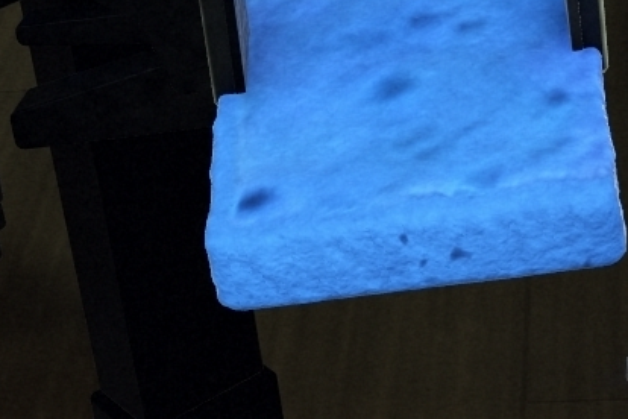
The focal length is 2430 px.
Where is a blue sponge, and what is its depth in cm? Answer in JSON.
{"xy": [387, 129], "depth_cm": 43.7}
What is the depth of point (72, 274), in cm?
220.4
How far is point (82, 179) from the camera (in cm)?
118.8
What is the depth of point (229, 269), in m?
0.417
